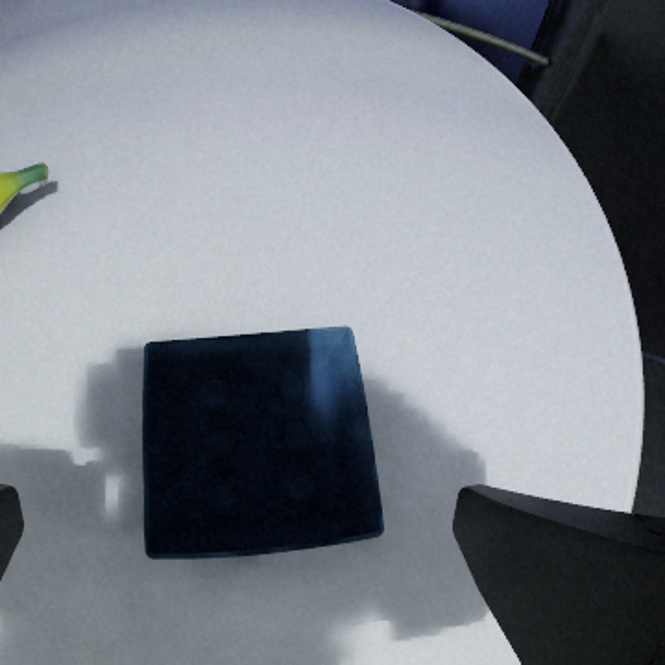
Prompt: In this picture, how far from the camera is the surface at (106, 159)?
Response: That's 7.5 inches.

Prompt: Say whether the blue cube located at (283, 473) is located less than 5 inches from the camera that shot this.
Response: Yes

Prompt: How far away does the surface at (209, 128) sit from the point where this was shot?
Response: Looks like 8.4 inches.

Prompt: Would you say the surface at (333, 551) is behind the surface at (518, 435), depth-wise, from the camera's view?
Response: No

